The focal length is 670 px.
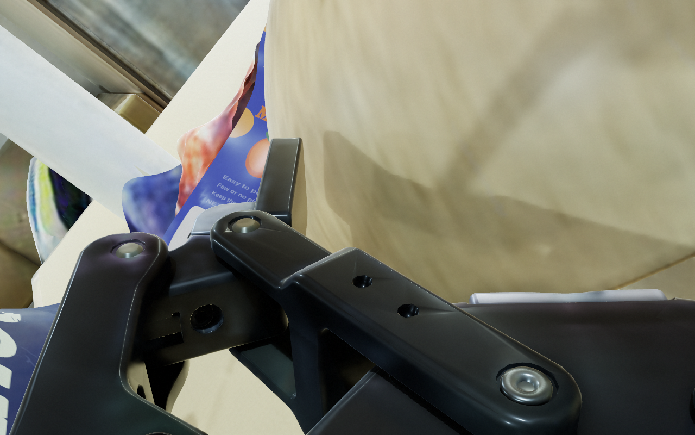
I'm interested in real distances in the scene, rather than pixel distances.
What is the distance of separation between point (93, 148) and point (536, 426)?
23.80 inches

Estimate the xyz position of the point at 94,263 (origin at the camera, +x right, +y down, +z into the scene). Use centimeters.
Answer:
(-3.9, 0.7, 10.5)

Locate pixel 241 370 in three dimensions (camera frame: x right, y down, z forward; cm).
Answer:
(-6.9, 9.9, 43.8)

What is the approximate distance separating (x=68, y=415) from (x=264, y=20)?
973 millimetres

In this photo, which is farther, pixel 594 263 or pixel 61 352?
pixel 594 263

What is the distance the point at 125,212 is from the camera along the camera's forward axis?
0.503m

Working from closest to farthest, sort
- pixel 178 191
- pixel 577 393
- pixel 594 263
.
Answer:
1. pixel 577 393
2. pixel 594 263
3. pixel 178 191

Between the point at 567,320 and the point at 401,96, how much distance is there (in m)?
0.066

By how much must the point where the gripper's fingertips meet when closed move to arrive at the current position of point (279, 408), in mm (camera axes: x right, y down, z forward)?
(-72, 126, 213)

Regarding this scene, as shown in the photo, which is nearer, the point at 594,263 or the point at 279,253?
the point at 279,253

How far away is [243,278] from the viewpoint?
0.113 meters

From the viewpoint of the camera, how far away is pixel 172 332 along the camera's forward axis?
0.113 m

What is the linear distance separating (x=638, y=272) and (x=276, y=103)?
110mm

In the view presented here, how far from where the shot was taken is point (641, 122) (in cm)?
11.7

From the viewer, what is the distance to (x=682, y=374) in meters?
0.085

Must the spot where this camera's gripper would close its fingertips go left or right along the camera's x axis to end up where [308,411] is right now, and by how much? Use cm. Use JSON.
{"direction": "left", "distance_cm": 3.9}

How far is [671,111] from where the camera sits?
11.5cm

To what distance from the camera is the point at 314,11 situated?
166mm

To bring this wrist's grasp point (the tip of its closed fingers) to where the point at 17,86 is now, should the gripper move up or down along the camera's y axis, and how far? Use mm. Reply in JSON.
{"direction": "up", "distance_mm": 93}

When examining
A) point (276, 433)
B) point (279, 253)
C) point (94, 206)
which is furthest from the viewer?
point (94, 206)

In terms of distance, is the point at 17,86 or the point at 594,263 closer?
the point at 594,263

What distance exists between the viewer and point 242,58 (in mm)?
950

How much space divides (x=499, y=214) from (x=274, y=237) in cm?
5.0

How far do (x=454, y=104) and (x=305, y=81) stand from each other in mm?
50

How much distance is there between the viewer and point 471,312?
9.7 centimetres

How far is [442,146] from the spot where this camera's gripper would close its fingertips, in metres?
0.034

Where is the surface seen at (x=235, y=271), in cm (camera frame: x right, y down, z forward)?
(-1.9, 0.9, 11.2)
